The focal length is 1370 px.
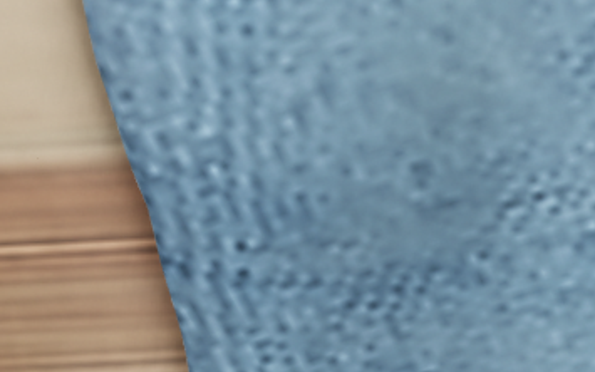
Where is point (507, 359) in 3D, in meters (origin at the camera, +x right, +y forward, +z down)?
(0.024, 0.154, 0.020)

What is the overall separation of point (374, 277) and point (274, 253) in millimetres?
11

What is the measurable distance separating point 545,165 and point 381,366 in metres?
0.03

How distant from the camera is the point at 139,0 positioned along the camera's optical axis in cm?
12.8

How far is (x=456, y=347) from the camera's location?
0.15 meters

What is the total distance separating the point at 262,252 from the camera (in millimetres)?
145

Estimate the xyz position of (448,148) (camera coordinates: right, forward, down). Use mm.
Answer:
(15, 138, -4)

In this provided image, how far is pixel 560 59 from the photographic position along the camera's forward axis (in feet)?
0.43

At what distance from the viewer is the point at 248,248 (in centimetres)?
14.4

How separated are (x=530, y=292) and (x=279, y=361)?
29mm

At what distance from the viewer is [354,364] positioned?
0.15m

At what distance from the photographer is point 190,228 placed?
0.467 feet

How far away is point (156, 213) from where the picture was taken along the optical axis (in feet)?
0.46

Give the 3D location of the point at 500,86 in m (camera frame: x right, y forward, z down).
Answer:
(0.020, 0.134, -0.010)

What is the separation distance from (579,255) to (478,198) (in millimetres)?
13

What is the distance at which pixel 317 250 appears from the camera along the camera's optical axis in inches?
5.71
